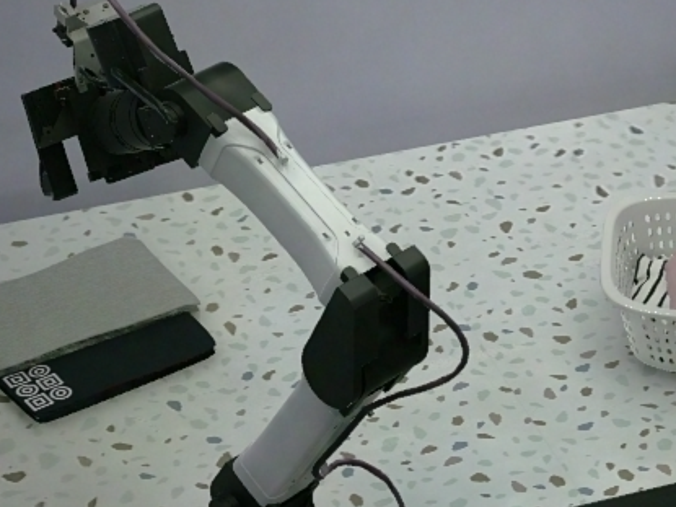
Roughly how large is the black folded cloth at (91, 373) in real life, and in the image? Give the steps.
Real size ~ 22.5 cm
Edge pixels: (11, 399), (211, 337)
Size in pixels = sqrt((211 - 11)**2 + (399 - 337)**2) = 209 px
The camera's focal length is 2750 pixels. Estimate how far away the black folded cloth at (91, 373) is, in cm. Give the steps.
Depth = focal length * real size / size in pixels = 2750 * 22.5 / 209 = 296.1 cm
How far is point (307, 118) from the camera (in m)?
3.235
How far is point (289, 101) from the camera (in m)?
3.214
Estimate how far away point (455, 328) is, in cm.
226.9
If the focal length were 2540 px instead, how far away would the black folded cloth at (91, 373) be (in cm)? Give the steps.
Depth = focal length * real size / size in pixels = 2540 * 22.5 / 209 = 273.4 cm
